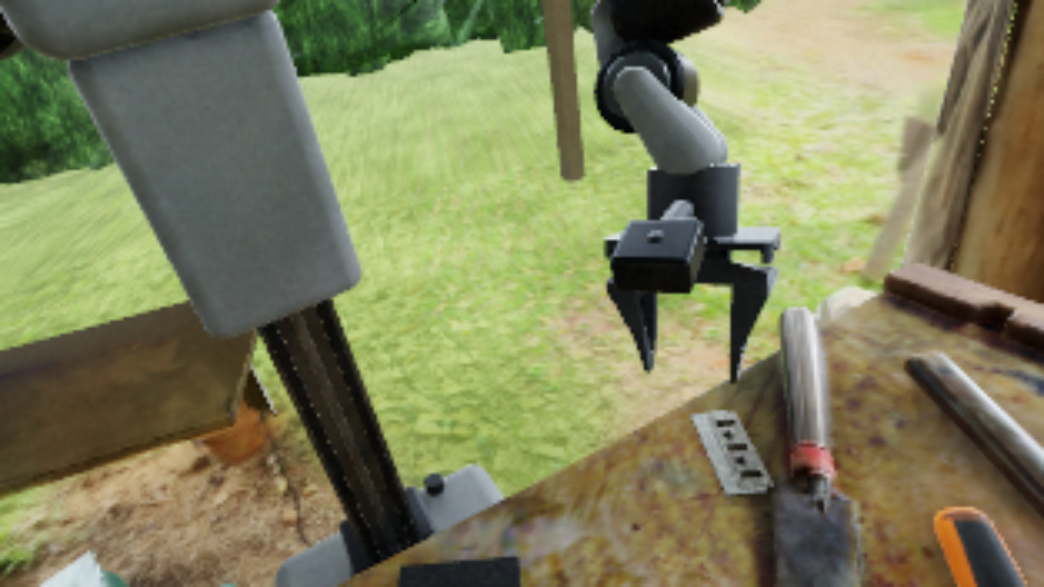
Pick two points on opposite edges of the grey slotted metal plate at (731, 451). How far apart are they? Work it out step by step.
True size ~ 7.5 cm
Edges: (714, 410), (750, 493)
Apparent size = sqrt((750 - 714)**2 + (493 - 410)**2) = 90 px
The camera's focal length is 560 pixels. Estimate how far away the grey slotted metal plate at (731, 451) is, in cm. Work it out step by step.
Distance from the camera = focal length * true size / apparent size = 560 * 7.5 / 90 = 46.7 cm
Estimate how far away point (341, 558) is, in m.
1.087
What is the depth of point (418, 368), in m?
1.855
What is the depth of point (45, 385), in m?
1.385
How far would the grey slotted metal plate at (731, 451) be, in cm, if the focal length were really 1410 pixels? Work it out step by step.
Distance from the camera = focal length * true size / apparent size = 1410 * 7.5 / 90 = 117.5 cm
